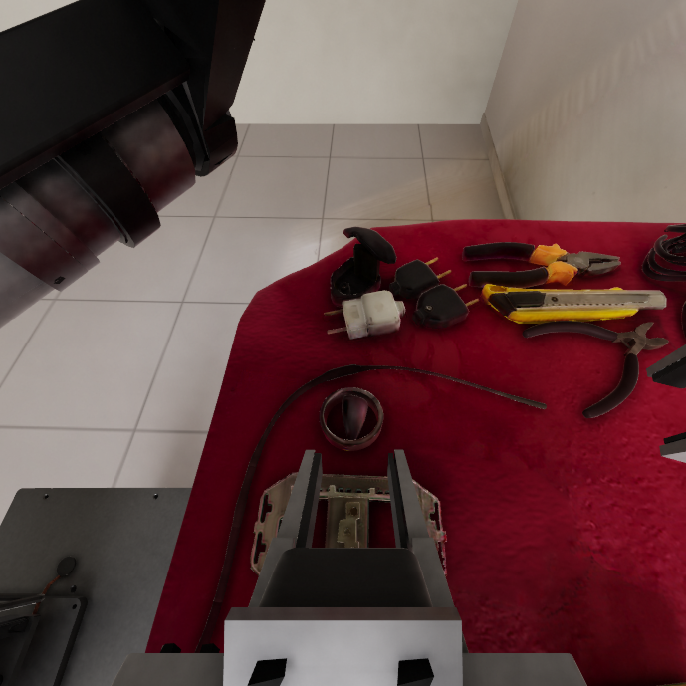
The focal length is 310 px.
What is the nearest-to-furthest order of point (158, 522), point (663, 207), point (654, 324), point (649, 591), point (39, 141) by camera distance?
point (39, 141)
point (649, 591)
point (654, 324)
point (158, 522)
point (663, 207)

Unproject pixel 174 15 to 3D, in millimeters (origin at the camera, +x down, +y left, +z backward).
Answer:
(-104, 53, -107)

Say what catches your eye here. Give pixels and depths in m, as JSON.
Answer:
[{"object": "yellow utility knife", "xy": [598, 306], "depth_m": 0.251}, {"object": "white plug adapter", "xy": [372, 309], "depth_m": 0.261}, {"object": "black handled cutting pliers", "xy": [638, 338], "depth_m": 0.245}]

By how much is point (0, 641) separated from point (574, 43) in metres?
2.02

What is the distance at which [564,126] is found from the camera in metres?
1.09

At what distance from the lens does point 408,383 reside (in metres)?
0.24

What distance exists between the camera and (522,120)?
4.660ft

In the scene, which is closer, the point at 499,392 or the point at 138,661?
the point at 138,661

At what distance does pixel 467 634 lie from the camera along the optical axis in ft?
0.53

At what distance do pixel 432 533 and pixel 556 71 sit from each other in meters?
1.67

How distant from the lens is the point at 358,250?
270 millimetres

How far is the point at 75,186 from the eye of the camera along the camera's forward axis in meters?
0.12

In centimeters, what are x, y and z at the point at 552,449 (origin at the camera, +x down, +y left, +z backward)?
(7.7, -15.0, -21.1)

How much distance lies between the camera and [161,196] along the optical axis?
14.3 centimetres

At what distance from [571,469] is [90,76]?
1.001 feet

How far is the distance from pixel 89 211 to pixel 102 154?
0.02 m

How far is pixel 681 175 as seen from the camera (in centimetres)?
64.8

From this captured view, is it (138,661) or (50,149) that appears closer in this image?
(138,661)
